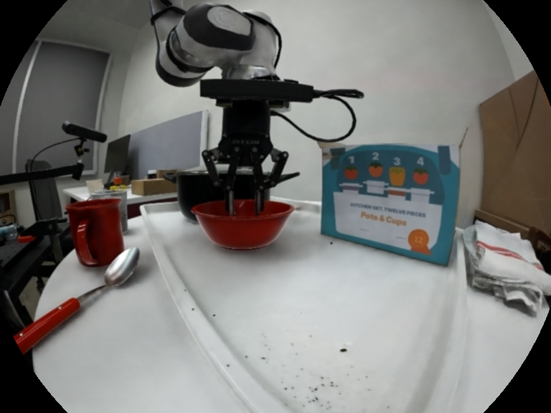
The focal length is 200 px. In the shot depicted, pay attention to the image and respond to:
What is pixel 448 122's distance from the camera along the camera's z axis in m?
0.675

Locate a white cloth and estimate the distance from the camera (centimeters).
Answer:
(481, 283), 13.4 centimeters

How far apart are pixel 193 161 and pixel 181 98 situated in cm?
64.6

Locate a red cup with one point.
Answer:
(105, 229)

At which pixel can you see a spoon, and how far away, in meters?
(117, 277), 0.168 meters

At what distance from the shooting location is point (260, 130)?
27.0cm

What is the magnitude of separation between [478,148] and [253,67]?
1.117m

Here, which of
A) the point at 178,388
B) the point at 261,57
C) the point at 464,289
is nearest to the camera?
the point at 178,388

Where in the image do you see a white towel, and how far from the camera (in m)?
(497, 260), 0.117 m

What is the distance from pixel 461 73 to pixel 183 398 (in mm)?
1404

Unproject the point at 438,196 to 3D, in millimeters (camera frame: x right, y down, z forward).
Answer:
(214, -14, 205)

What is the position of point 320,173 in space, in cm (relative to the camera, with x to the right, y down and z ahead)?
(23.2, -16.9, 101.7)

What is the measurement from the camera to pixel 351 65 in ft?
2.756

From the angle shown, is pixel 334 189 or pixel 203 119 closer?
pixel 334 189

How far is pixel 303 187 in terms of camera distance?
1.069m

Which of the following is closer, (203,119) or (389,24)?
(389,24)

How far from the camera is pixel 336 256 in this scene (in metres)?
0.267

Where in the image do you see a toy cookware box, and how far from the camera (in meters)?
(382, 189), 0.269 meters

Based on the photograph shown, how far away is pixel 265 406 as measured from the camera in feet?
0.161

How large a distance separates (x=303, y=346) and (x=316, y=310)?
0.043m

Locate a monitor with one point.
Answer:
(120,154)

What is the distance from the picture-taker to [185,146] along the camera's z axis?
1.312 meters

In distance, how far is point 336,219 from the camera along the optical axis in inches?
13.32
